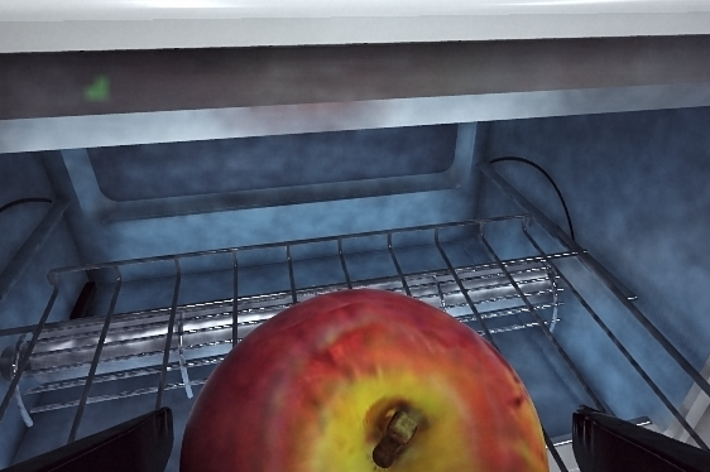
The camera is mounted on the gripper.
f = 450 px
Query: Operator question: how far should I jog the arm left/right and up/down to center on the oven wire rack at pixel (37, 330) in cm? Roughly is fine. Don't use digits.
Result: Twelve centimetres to the left, then zero centimetres up.
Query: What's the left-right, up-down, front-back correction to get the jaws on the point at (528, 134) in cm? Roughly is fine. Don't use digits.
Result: Nine centimetres to the right, then nine centimetres up, then sixteen centimetres forward.
